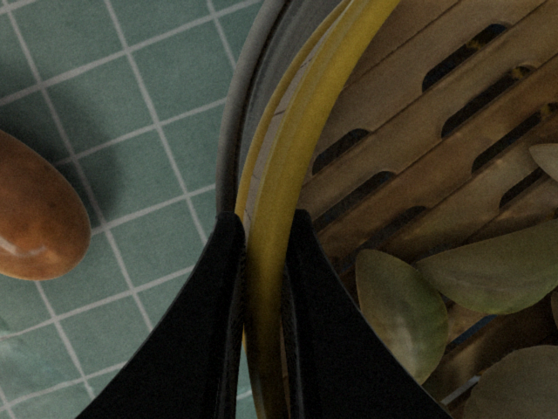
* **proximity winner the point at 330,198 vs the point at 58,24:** the point at 330,198
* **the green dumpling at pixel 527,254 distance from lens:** 13.2 centimetres
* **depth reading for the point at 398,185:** 14.2 centimetres
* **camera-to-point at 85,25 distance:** 24.5 centimetres
